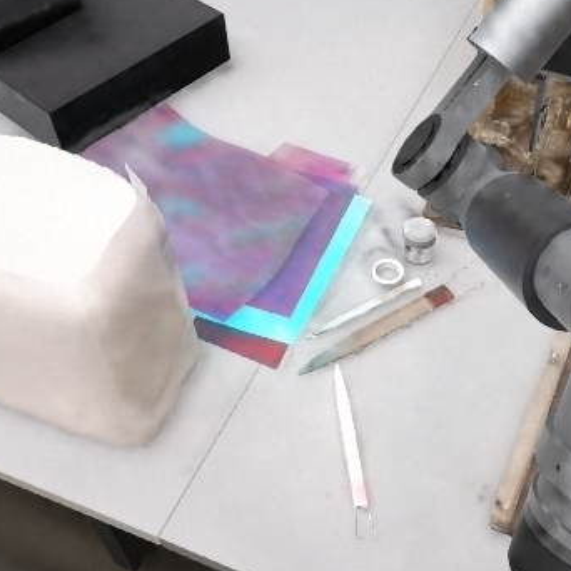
By my estimate, the black flat box at (x=45, y=72) is 1.3 metres from the camera.
For the spot at pixel (x=209, y=171) versus the spot at pixel (x=456, y=111), closer to the camera is the spot at pixel (x=456, y=111).
Between the spot at pixel (x=134, y=84) and the spot at pixel (x=505, y=114), the one more in the foreground is the spot at pixel (x=505, y=114).
The black flat box at (x=45, y=72) lies at a distance from the spot at pixel (x=293, y=241) of about 0.5 metres.
In camera coordinates, the spot at pixel (x=293, y=241) has a depth of 1.2 metres.
Along the camera's viewing axis, the spot at pixel (x=157, y=25) is 1.4 metres out.
